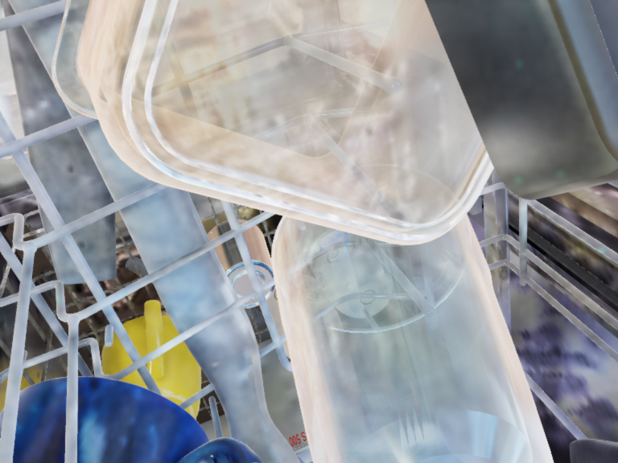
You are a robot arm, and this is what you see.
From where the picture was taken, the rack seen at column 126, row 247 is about 55cm away.
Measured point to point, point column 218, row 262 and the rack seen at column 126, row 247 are 37cm apart.
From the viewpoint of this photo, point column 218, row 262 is 22cm away.
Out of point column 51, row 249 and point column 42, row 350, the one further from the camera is point column 42, row 350.
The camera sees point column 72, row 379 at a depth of 16cm.
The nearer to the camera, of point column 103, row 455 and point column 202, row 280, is point column 103, row 455.
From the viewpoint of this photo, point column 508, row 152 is 7cm away.
